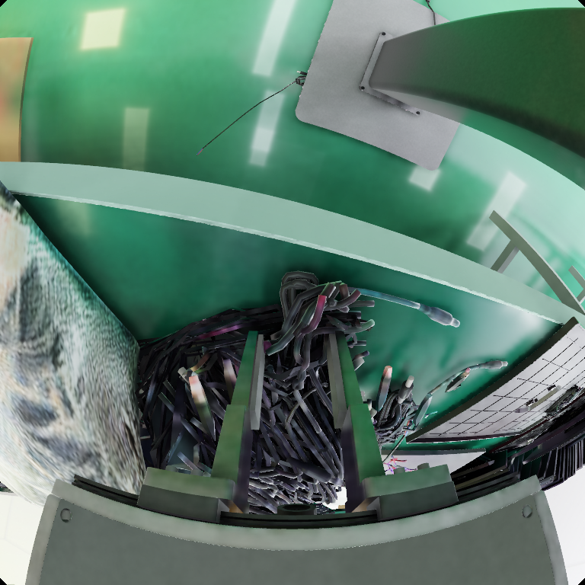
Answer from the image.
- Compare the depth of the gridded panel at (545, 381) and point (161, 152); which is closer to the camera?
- Closer: the gridded panel at (545, 381)
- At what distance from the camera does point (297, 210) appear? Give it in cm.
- About 14.7 centimeters.
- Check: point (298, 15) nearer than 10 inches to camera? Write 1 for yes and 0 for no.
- 0
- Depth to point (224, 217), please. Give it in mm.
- That's 122 millimeters.
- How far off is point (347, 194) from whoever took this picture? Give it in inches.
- Point (347, 194) sits about 34.8 inches away.
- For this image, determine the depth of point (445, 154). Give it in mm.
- Around 760 millimeters.
